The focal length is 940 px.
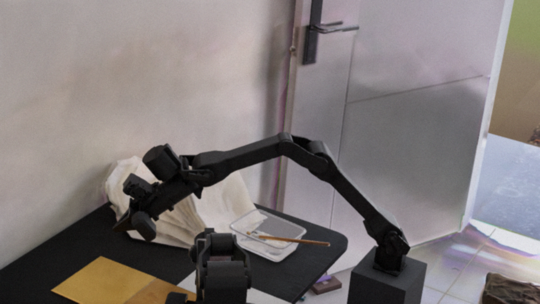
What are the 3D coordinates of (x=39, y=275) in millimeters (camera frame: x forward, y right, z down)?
(2117, -521, 278)

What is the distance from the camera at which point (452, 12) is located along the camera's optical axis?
331.1cm

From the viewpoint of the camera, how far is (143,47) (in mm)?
2392

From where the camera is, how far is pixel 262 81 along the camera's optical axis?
3.001m

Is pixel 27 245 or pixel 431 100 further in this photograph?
pixel 431 100

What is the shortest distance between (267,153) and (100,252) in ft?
1.603

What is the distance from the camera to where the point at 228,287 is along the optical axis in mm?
1487

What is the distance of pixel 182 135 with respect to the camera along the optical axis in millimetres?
2676

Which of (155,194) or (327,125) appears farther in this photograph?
(327,125)

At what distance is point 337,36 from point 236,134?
475mm

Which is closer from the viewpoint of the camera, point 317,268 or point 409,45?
point 317,268

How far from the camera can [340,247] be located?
2313 mm

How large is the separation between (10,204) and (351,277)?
2.653 feet

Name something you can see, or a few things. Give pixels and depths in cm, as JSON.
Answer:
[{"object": "brush", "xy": [260, 237], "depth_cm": 228.9}]

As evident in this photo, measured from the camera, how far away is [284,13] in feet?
9.907

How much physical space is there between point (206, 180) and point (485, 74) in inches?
71.67

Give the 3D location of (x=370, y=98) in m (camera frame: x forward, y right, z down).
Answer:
(3.265, 0.352, -0.185)

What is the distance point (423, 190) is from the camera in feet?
11.902
